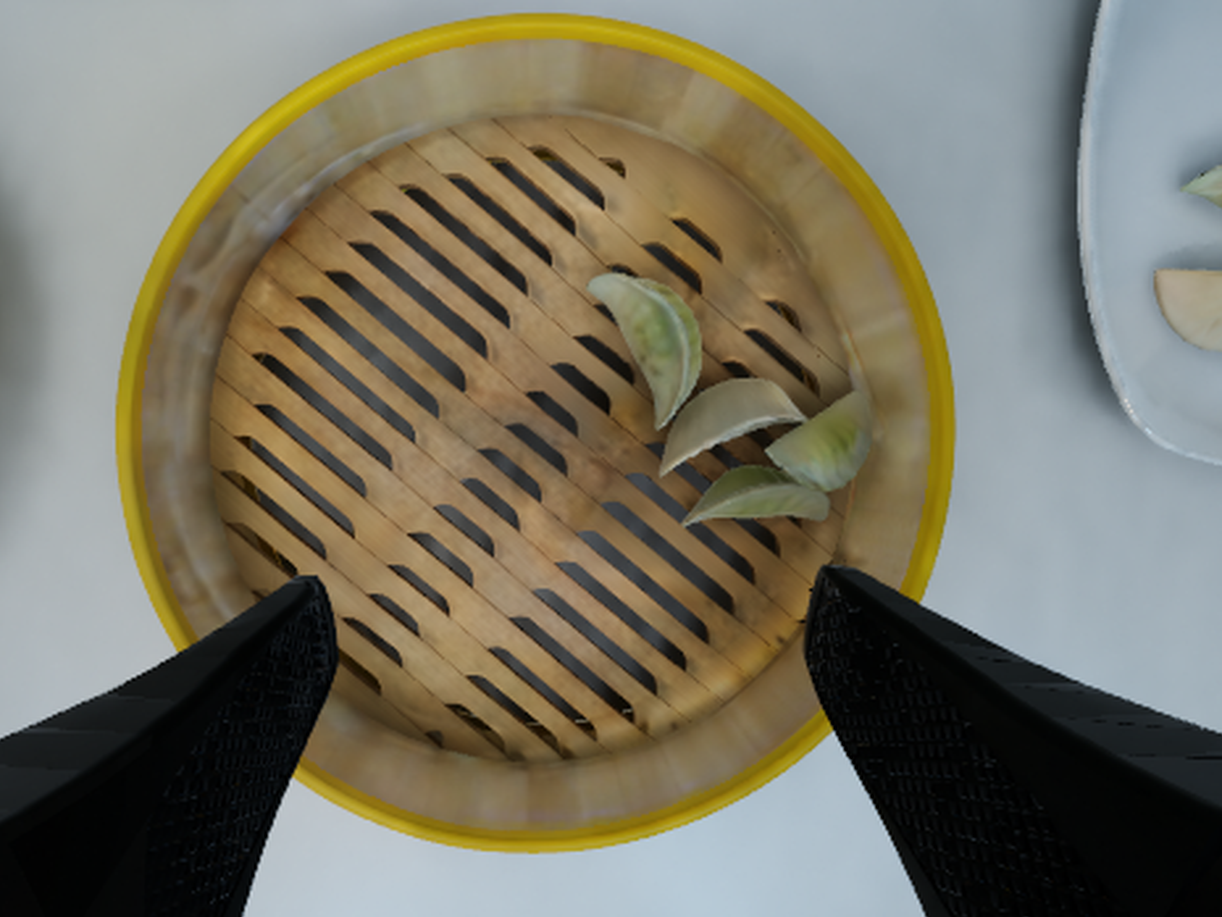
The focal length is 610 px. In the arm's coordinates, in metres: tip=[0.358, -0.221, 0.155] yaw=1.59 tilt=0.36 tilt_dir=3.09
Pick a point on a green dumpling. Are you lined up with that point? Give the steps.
Green dumpling: at (668, 324)
Where the gripper would land: (549, 531)
Offset right in the image ≈ 0.040 m
Offset up in the image ≈ 0.071 m
Image right, in the arm's axes = (cos(yaw), sin(yaw)) = (cos(1.59), sin(1.59)) = (-0.019, 1.000)
Image up, in the arm's axes = (-sin(yaw), cos(yaw)) = (-1.000, -0.019)
Move = offset right × image right + offset up × image up = 0.040 × (-0.019, 1.000) + 0.071 × (-1.000, -0.019) = (-0.072, 0.039) m
Goal = tip + move = (0.358, -0.221) + (-0.072, 0.039) = (0.286, -0.182) m
Length of the move = √((-0.072)² + 0.039²) = 0.082 m
Lined up (within 0.02 m)? 0.082 ≥ 0.02, so no
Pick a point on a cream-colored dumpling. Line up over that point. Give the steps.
Cream-colored dumpling: at (1191, 311)
Where the gripper would land: (549, 531)
Offset right in the image ≈ 0.259 m
Offset up in the image ≈ 0.081 m
Image right, in the arm's axes = (cos(yaw), sin(yaw)) = (cos(1.59), sin(1.59)) = (-0.019, 1.000)
Image up, in the arm's axes = (-sin(yaw), cos(yaw)) = (-1.000, -0.019)
Move = offset right × image right + offset up × image up = 0.259 × (-0.019, 1.000) + 0.081 × (-1.000, -0.019) = (-0.086, 0.257) m
Goal = tip + move = (0.358, -0.221) + (-0.086, 0.257) = (0.272, 0.036) m
Length of the move = √((-0.086)² + 0.257²) = 0.271 m
Lined up already (within 0.02 m)? 0.271 ≥ 0.02, so no
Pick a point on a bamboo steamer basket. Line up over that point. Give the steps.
Bamboo steamer basket: at (860, 324)
Where the gripper would land: (549, 531)
Offset right in the image ≈ 0.111 m
Offset up in the image ≈ 0.073 m
Image right, in the arm's axes = (cos(yaw), sin(yaw)) = (cos(1.59), sin(1.59)) = (-0.019, 1.000)
Image up, in the arm's axes = (-sin(yaw), cos(yaw)) = (-1.000, -0.019)
Move = offset right × image right + offset up × image up = 0.111 × (-0.019, 1.000) + 0.073 × (-1.000, -0.019) = (-0.075, 0.110) m
Goal = tip + move = (0.358, -0.221) + (-0.075, 0.110) = (0.283, -0.111) m
Length of the move = √((-0.075)² + 0.110²) = 0.133 m
Lined up already (within 0.02 m)? 0.133 ≥ 0.02, so no
